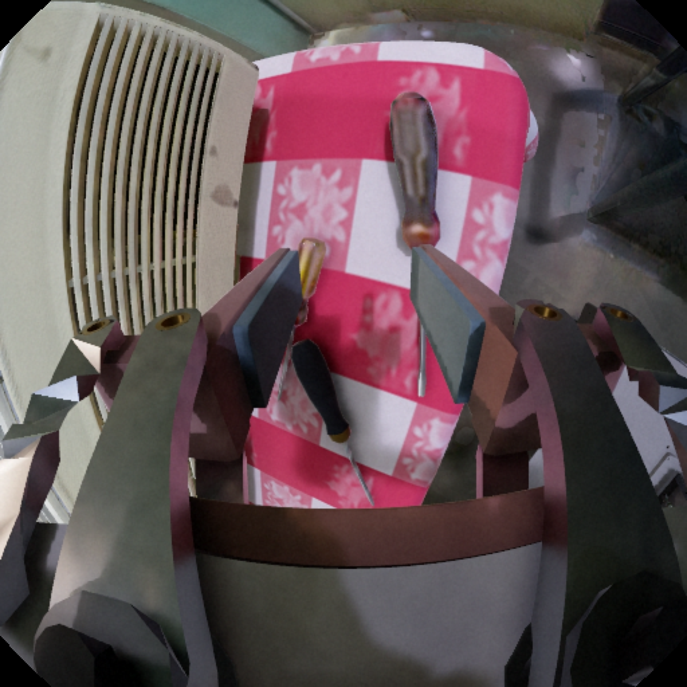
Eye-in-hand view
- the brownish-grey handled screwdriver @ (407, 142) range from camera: 17.6 centimeters
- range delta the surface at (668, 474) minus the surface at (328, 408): 12.7 centimeters
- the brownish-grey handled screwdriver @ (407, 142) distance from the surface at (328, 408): 23.4 centimeters
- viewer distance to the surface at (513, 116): 16.3 centimeters
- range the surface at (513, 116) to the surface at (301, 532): 26.6 centimeters
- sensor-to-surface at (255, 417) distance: 37.2 centimeters
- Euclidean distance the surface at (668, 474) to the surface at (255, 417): 95.7 centimeters
